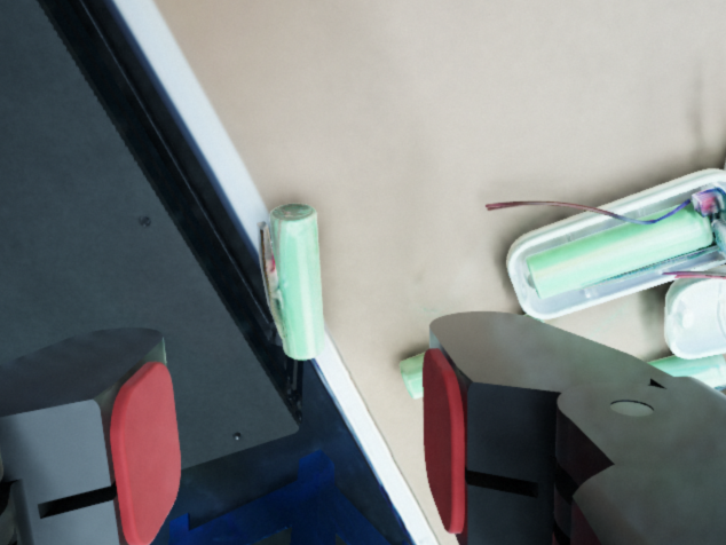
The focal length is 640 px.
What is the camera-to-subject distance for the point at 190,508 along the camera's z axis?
1261 millimetres

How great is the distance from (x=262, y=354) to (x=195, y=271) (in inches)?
4.43

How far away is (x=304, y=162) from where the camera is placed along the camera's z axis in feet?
0.608

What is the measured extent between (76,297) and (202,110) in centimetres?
41.0

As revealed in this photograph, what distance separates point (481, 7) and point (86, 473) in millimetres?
143

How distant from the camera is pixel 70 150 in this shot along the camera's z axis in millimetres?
466

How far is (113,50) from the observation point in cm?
57.2

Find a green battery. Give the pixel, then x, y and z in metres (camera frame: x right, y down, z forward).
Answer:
(296,229), at (-0.019, -0.012, 0.180)

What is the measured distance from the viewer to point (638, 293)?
21.5 centimetres

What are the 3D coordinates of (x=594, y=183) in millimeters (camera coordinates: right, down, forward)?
(69, -26, 194)

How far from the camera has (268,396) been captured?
59.6 cm

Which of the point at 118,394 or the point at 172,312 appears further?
the point at 172,312

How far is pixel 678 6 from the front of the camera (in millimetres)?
171

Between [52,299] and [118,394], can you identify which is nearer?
[118,394]

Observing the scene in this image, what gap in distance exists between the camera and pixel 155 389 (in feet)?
0.436

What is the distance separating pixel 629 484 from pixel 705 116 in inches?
5.72

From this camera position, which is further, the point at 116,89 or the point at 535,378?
the point at 116,89

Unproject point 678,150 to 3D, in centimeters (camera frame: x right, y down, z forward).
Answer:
(9.1, -3.5, 19.1)
